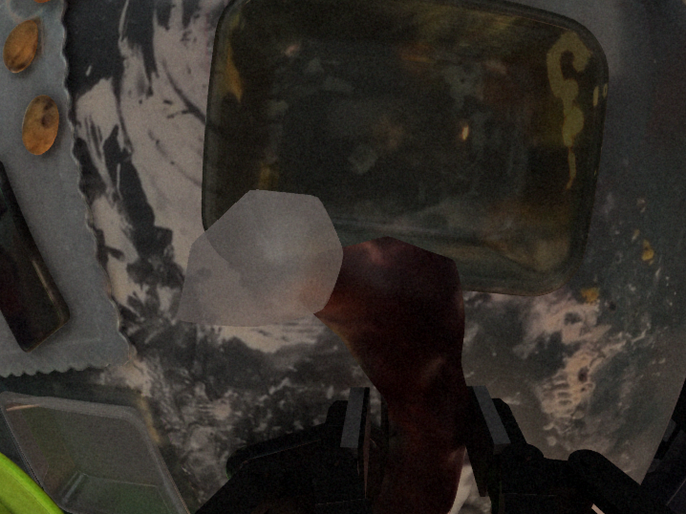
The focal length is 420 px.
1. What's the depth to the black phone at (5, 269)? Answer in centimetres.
26.6 cm
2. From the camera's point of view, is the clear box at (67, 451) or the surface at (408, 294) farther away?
the clear box at (67, 451)
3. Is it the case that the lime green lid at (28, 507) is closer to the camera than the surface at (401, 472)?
no
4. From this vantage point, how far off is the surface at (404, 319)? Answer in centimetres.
12.5 cm
